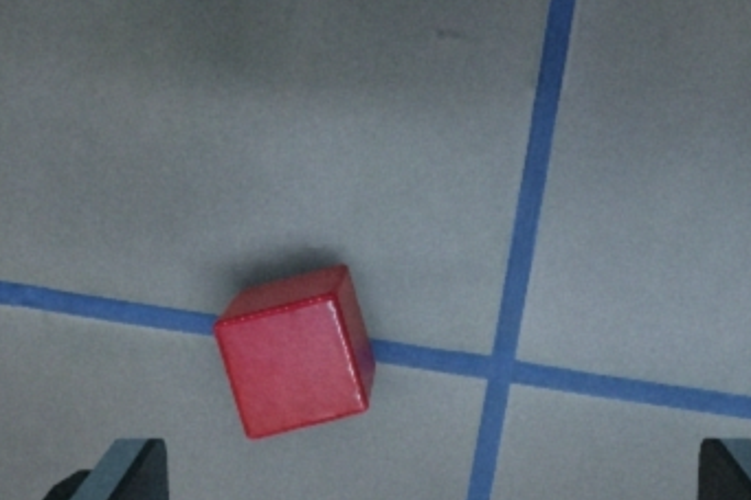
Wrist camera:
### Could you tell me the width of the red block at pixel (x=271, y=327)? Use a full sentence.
A gripper closing on the red block at pixel (x=271, y=327) needs an opening of about 6.0 cm.

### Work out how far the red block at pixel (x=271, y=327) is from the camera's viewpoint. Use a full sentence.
The range from the camera to the red block at pixel (x=271, y=327) is 34.2 cm.

